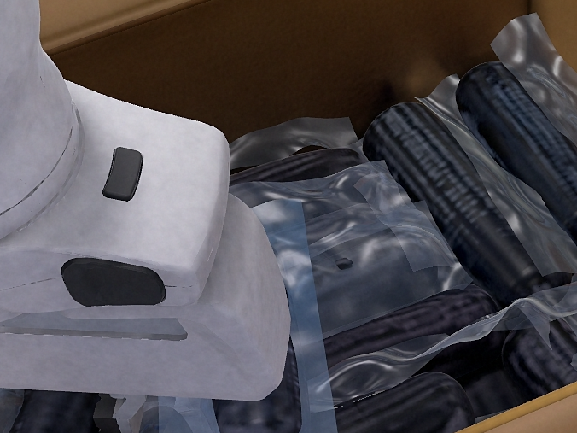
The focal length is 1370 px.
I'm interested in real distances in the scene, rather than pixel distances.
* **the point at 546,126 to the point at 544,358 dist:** 13.9 centimeters
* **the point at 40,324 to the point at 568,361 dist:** 28.1 centimeters
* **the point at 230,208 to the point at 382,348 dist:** 21.5 centimeters
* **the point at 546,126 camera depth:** 73.6 centimeters
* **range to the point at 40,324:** 48.4 centimeters
